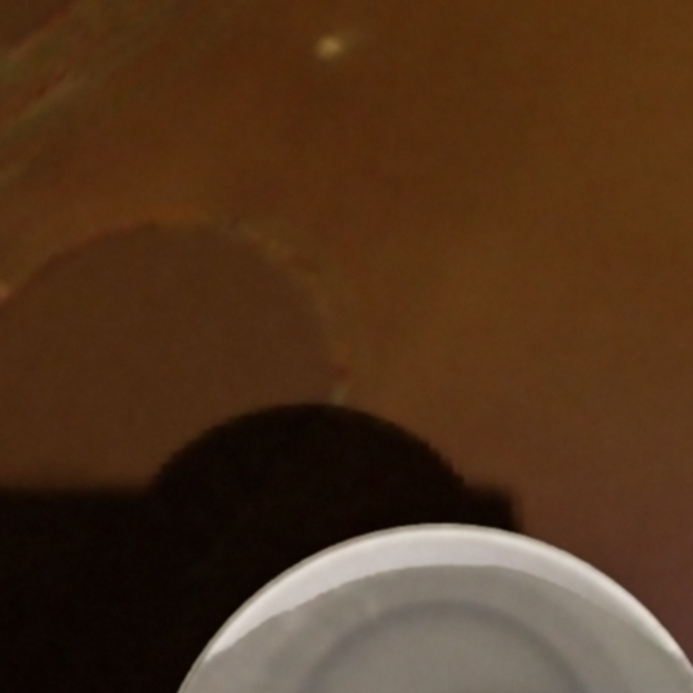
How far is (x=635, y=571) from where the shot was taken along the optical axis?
6.88 inches

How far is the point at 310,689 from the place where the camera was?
0.167 m

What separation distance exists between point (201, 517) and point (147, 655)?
0.029 m

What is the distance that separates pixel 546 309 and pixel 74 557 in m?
0.112

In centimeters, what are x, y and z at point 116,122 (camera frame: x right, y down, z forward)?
(-5.1, -5.0, 22.1)

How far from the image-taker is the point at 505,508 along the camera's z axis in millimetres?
182

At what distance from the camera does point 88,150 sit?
220 mm

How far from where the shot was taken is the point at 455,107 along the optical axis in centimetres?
21.2

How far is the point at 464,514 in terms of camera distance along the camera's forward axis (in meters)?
0.183

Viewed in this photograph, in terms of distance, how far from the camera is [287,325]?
0.201 metres

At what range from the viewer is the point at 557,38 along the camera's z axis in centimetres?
21.5

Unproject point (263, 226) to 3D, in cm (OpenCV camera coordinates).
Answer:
(-1.8, -2.6, 20.9)

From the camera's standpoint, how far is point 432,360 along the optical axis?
0.194 m

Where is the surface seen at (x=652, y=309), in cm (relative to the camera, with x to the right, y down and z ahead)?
(6.6, -0.8, 19.2)
